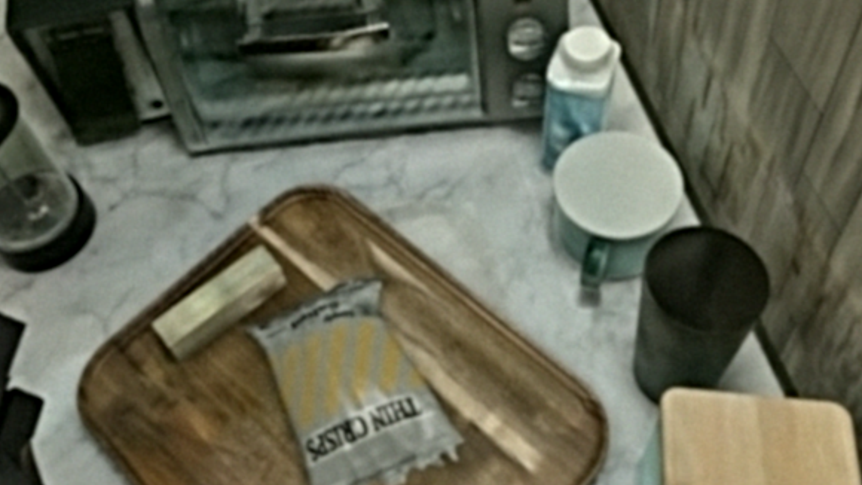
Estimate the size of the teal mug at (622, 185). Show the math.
True span ≈ 11.1 cm
Opposite edges: (553, 185), (681, 185)
Apparent span = 681 - 553 = 128 px
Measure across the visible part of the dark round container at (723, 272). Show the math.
True span ≈ 8.5 cm
Opposite edges: (639, 310), (756, 323)
Apparent span = √((756 - 639)² + (323 - 310)²) = 118 px
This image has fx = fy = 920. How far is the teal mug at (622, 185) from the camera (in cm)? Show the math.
Distance = focal length · true span / apparent span = 920 · 11.1 / 128 = 79.8 cm
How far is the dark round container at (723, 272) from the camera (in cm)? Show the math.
Distance = focal length · true span / apparent span = 920 · 8.5 / 118 = 66.3 cm
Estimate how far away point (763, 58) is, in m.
0.688
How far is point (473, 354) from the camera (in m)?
0.805
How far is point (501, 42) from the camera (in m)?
0.871
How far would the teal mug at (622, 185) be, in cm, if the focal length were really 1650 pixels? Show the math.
Distance = focal length · true span / apparent span = 1650 · 11.1 / 128 = 143.1 cm
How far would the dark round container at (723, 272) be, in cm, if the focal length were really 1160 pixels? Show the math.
Distance = focal length · true span / apparent span = 1160 · 8.5 / 118 = 83.6 cm
